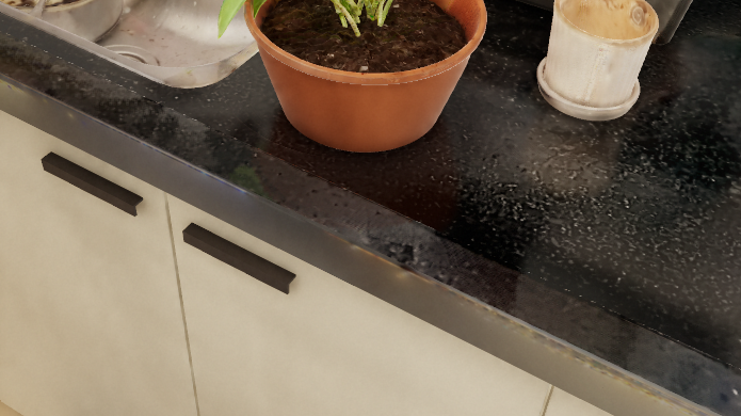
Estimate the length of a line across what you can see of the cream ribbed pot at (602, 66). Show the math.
Actual size: about 9.1 cm
Opposite edges: (549, 40), (642, 64)
Apparent size = sqrt((642 - 549)^2 + (64 - 40)^2) = 96 px
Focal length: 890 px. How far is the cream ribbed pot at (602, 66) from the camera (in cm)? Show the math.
Depth = focal length * actual size / apparent size = 890 * 9.1 / 96 = 84.4 cm
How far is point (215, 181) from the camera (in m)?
0.748
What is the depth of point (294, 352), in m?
0.901
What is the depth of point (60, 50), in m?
0.886
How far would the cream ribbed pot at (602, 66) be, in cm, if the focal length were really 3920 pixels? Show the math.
Depth = focal length * actual size / apparent size = 3920 * 9.1 / 96 = 371.6 cm
